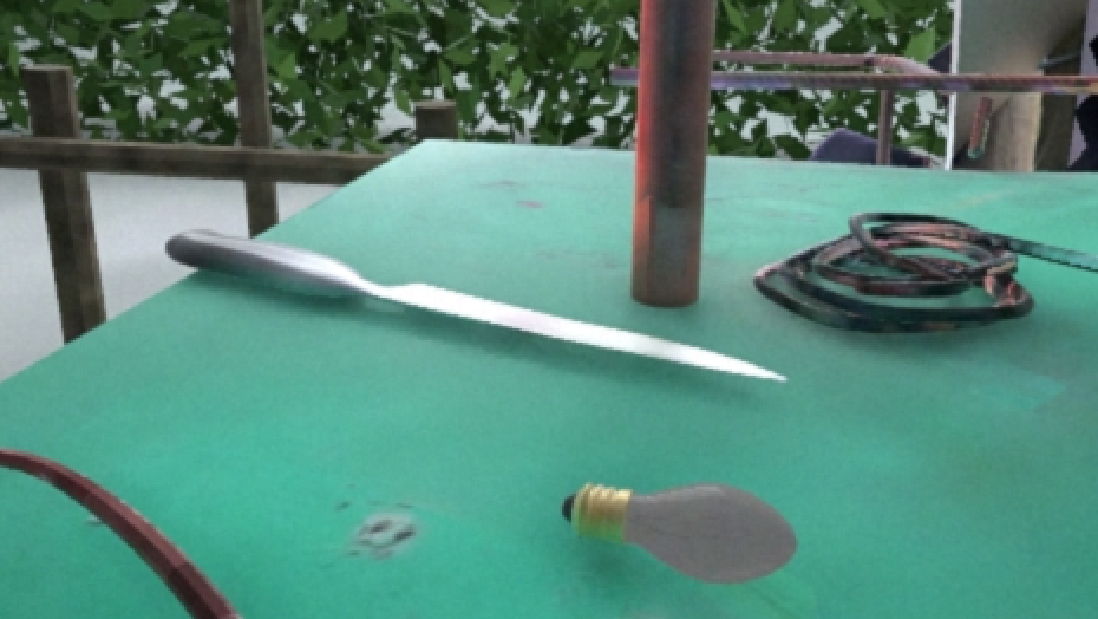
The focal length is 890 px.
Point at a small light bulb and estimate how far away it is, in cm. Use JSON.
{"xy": [711, 518], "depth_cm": 18.5}
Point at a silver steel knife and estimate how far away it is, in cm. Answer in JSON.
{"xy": [279, 270], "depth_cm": 33.7}
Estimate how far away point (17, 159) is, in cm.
107.1
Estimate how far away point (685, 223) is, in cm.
34.0
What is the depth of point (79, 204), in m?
1.129
